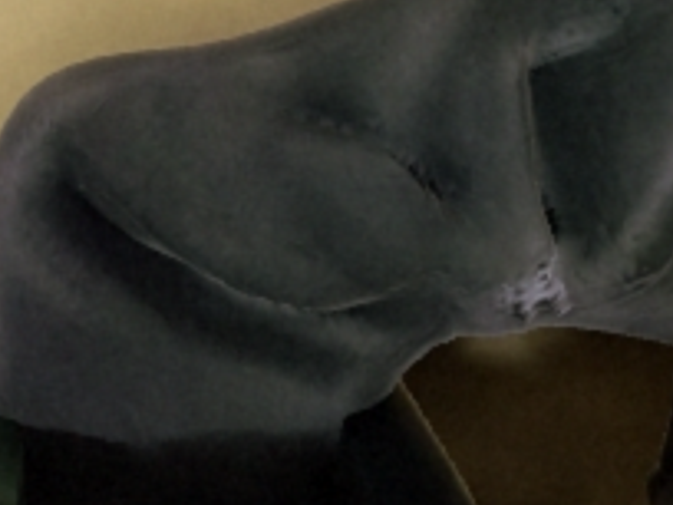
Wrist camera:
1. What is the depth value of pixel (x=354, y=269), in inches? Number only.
4.4
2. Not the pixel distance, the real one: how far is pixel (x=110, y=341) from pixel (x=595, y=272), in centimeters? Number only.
3.9
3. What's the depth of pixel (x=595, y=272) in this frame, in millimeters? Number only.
118
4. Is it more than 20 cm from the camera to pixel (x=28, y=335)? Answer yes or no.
No.
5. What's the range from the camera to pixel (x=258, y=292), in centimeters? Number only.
11.0
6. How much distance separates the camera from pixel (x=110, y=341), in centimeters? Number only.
11.2
